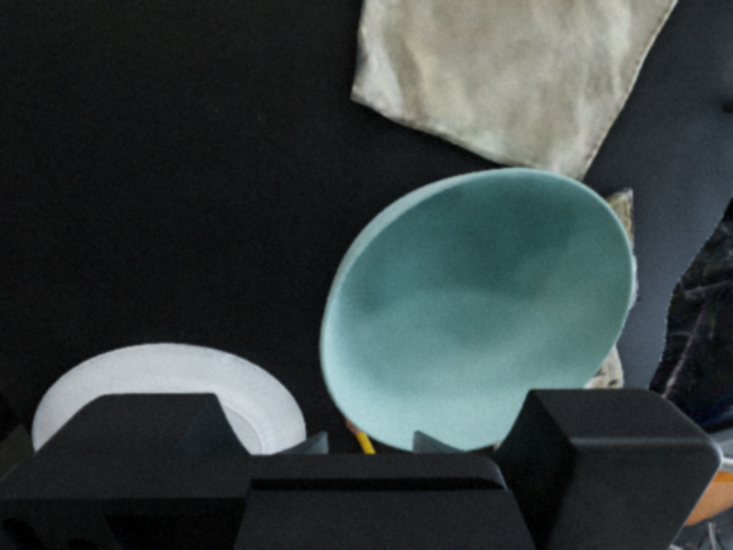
Let me know whether the teal bowl at x=427, y=332 is farther from the camera than 6 in. True or false?
true
From the camera, how far is point x=686, y=220? A rough figure will do.
10 in
What depth does the camera see point x=554, y=239 at? A rough figure will do.
8 in
